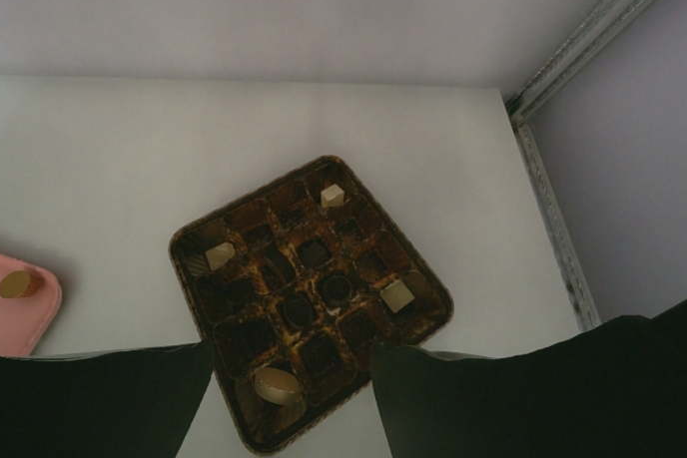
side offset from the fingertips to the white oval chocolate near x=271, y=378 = 2.8 cm to the left.
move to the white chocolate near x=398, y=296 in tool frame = 8.9 cm to the right, 6.6 cm down and 11.7 cm forward.
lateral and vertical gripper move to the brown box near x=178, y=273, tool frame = 10.3 cm to the left and 3.0 cm down.
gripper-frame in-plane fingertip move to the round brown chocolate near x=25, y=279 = 27.5 cm to the left and 5.6 cm down.
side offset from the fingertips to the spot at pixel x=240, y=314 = 5.4 cm to the left.
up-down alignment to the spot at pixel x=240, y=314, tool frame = 6.6 cm down.
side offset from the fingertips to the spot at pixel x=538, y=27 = 27.5 cm to the right.
